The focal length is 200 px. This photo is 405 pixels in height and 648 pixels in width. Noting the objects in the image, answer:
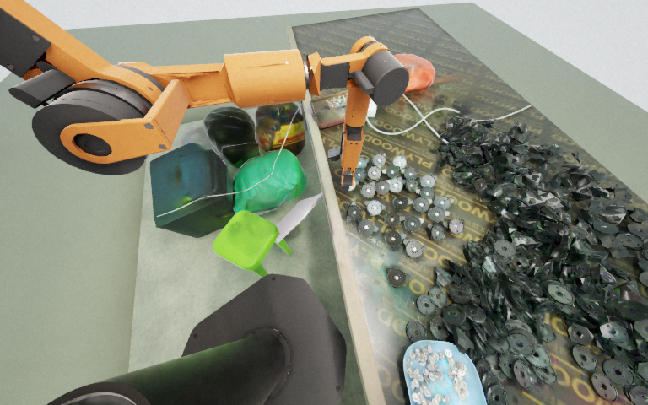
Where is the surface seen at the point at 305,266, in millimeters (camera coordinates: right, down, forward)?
(-116, 389, 1197)

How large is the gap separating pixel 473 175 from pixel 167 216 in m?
1.33

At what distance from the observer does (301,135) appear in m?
1.51

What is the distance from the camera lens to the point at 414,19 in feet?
4.21

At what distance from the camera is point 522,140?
0.66m

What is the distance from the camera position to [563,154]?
0.69 m

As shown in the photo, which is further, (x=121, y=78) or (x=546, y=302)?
(x=546, y=302)

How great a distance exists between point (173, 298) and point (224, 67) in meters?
1.34

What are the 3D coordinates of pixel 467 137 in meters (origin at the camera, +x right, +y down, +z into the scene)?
(0.507, -0.228, 0.691)

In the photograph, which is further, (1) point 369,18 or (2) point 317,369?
(1) point 369,18

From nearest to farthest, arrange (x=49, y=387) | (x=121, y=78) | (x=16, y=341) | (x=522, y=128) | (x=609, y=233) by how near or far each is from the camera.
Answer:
(x=121, y=78) → (x=609, y=233) → (x=522, y=128) → (x=49, y=387) → (x=16, y=341)

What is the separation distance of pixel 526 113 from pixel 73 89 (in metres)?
1.25

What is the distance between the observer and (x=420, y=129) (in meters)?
0.76

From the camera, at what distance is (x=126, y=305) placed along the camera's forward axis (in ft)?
3.57

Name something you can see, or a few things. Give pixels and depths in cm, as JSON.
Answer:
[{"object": "dark disc", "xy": [542, 364], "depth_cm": 39.1}, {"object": "blue bowl", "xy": [444, 388], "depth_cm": 38.1}, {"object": "shallow rectangular tray", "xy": [321, 117], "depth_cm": 78.3}, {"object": "lime stool", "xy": [251, 243], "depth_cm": 83.7}]

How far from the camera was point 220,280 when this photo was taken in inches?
45.40

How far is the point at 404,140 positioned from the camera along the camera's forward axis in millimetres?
725

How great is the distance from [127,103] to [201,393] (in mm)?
315
